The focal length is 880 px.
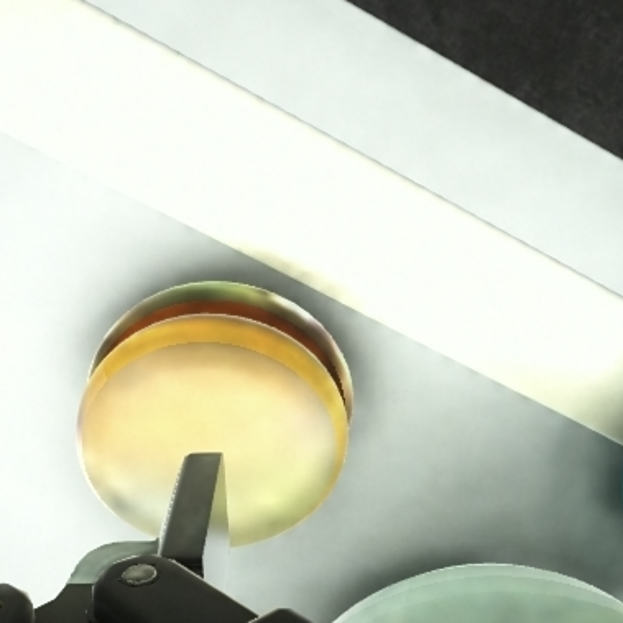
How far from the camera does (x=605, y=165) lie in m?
0.22

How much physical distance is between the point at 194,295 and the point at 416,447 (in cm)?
7.9

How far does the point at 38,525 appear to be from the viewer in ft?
0.83

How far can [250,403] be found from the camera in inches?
7.87

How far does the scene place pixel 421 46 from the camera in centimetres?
20.7

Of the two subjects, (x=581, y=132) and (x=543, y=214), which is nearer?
(x=543, y=214)

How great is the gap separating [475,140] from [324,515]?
0.374 feet

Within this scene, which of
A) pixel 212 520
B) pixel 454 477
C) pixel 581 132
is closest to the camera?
pixel 212 520

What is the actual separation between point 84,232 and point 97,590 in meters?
0.13

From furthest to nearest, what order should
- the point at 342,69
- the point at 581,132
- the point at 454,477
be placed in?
the point at 581,132, the point at 454,477, the point at 342,69

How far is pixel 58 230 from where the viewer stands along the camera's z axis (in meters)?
0.22

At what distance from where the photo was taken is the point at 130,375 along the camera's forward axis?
19.7 cm

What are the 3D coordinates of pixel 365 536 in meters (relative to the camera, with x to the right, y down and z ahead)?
(0.016, 0.066, 0.257)

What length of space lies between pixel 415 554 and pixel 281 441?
80 mm

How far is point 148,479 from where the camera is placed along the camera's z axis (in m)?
0.21

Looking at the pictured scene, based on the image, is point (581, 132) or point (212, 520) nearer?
point (212, 520)

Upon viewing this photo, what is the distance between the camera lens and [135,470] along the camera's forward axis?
206 millimetres

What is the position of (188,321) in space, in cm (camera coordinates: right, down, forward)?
(-2.8, 0.2, 20.1)

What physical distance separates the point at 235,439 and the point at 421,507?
7.6 centimetres

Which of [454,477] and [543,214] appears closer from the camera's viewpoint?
[543,214]

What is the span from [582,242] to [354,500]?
0.315 feet

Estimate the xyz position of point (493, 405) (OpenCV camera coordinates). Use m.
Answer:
(0.050, 0.026, 0.242)

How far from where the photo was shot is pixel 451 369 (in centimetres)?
23.7
